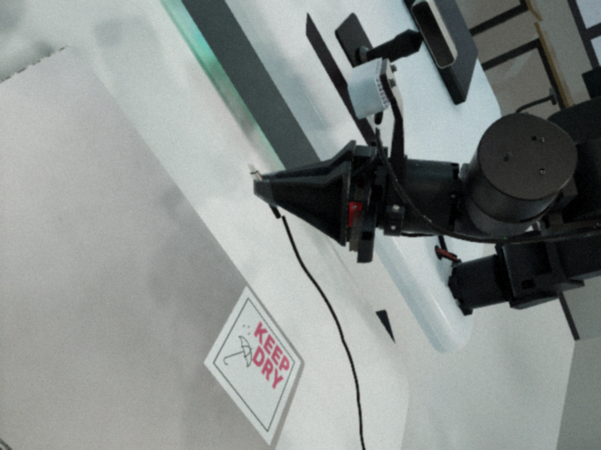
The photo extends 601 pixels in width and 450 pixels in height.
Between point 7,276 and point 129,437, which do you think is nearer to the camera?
point 7,276

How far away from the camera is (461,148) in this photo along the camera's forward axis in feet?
3.250

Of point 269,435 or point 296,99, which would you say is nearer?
point 269,435

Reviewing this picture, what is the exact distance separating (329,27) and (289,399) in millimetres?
417

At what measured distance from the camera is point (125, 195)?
0.420 metres

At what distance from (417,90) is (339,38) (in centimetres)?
23.0

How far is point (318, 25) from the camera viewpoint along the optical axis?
0.669 m

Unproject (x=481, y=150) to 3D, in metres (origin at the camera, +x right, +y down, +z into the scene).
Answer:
(0.115, -0.047, 0.386)

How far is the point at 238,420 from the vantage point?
443mm

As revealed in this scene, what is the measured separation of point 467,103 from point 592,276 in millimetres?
518

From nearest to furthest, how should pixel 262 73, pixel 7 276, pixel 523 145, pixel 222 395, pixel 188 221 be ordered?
1. pixel 7 276
2. pixel 523 145
3. pixel 222 395
4. pixel 188 221
5. pixel 262 73

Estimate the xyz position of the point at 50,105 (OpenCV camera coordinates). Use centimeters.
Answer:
(-16.0, -7.7, 38.9)

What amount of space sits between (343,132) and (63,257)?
36.0 cm

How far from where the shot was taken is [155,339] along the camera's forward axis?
0.401 m

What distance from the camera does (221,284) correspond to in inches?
18.76

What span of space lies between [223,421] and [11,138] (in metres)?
0.235

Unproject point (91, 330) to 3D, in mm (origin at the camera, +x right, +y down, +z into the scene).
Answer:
(-124, 63, 361)

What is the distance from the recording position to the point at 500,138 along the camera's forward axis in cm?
38.7

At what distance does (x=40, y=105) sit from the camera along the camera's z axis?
0.383 m

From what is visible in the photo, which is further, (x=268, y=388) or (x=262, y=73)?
(x=262, y=73)

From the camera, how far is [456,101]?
102.2cm

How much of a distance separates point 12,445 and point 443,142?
755mm

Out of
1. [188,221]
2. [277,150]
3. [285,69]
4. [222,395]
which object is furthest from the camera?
[277,150]
